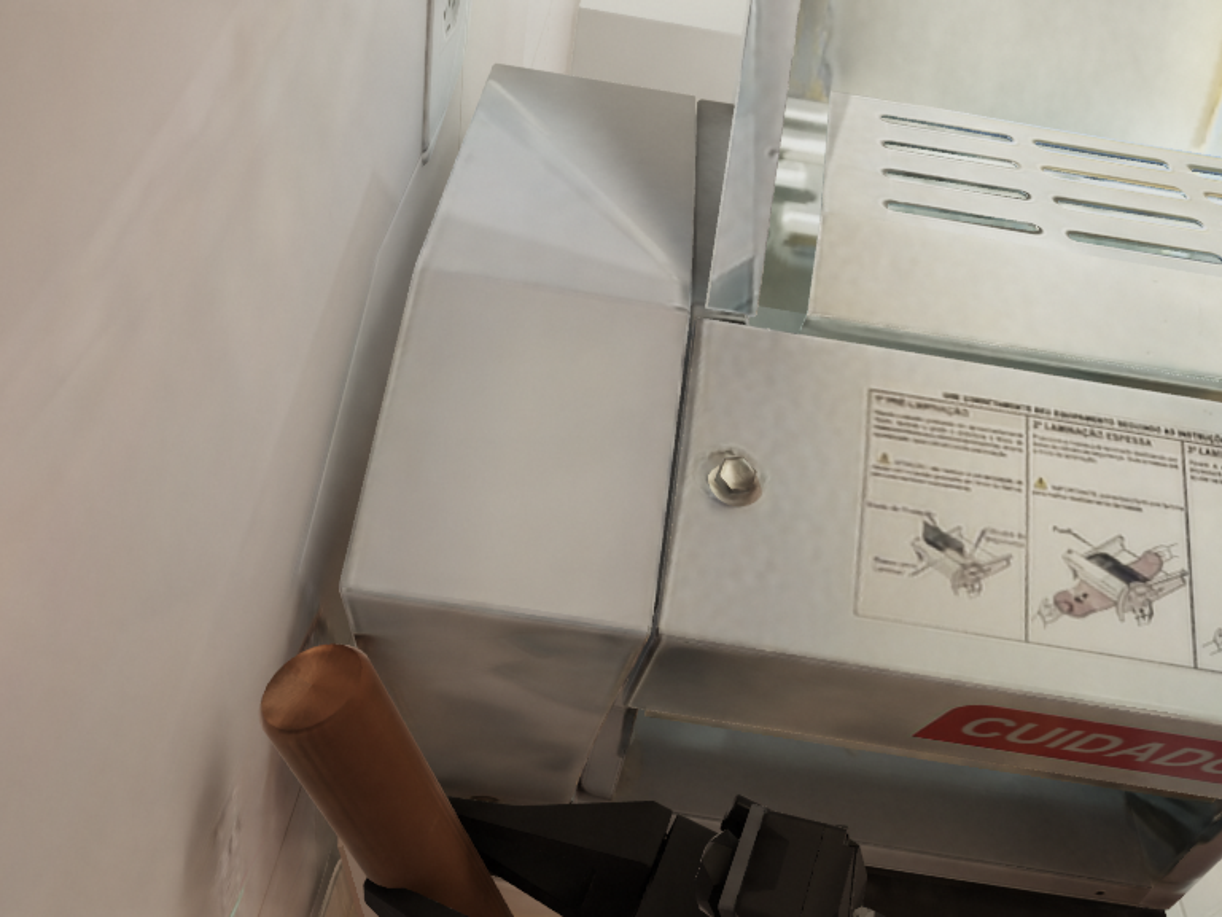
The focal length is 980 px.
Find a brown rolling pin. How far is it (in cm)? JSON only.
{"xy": [323, 690], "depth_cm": 24.5}
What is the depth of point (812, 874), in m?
0.200
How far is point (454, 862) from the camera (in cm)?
28.3
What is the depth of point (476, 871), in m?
0.296
